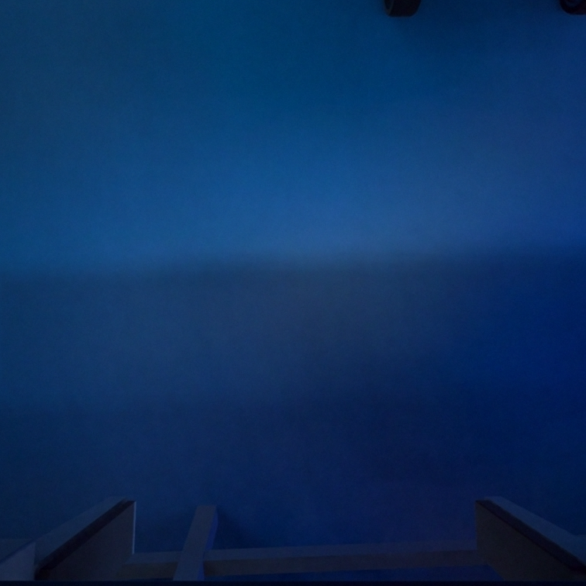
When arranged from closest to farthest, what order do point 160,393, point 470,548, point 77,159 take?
point 470,548 < point 77,159 < point 160,393

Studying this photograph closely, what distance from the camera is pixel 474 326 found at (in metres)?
1.025

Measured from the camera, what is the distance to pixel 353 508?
107.9 centimetres

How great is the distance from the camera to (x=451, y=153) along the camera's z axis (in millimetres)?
978

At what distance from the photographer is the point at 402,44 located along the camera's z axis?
0.951 meters

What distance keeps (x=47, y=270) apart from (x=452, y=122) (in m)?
0.826

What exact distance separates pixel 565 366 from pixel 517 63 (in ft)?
1.943

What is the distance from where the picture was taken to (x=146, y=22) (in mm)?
945

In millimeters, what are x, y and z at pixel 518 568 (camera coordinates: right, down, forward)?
(44, 54, 101)

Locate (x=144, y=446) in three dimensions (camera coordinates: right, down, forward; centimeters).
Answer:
(-30.5, 31.6, 106.0)

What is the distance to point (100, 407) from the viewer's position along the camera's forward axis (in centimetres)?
104.8

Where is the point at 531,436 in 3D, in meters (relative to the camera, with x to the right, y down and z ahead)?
(0.489, 0.295, 1.057)

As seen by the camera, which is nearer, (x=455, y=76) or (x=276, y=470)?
(x=455, y=76)

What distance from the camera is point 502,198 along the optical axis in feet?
3.246

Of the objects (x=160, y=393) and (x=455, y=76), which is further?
(x=160, y=393)

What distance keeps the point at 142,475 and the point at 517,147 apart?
98.9 centimetres

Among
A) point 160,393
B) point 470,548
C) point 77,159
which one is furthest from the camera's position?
point 160,393

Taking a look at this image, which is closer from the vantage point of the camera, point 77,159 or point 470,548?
point 470,548

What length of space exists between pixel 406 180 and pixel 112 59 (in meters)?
0.591

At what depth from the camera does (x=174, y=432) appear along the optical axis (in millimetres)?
1056

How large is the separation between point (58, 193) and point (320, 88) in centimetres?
53.5

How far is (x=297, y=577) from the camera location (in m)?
1.101

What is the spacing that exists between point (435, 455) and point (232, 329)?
1.614 feet
